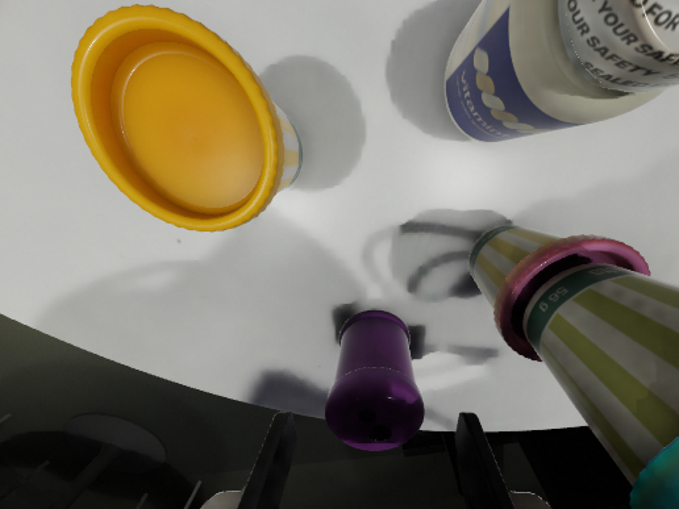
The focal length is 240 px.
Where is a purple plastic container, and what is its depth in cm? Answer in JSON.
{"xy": [382, 330], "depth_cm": 13.5}
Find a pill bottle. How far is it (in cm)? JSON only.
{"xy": [511, 96], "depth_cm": 6.4}
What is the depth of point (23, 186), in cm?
12.1
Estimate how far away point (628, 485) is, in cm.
26.4
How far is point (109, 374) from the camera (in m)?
1.143
